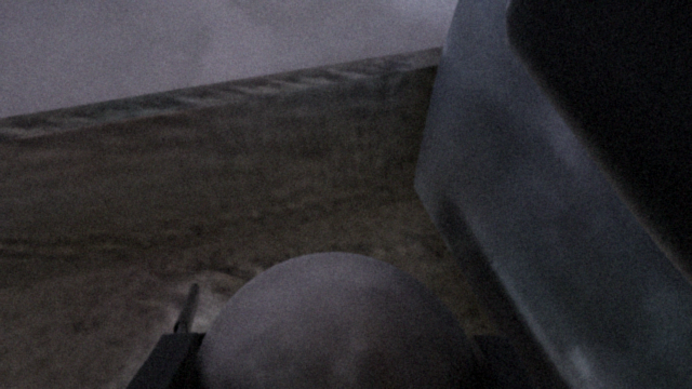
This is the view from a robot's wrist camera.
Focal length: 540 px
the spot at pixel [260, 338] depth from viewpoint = 91 millimetres
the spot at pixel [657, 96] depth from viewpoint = 109 millimetres
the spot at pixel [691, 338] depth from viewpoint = 152 millimetres
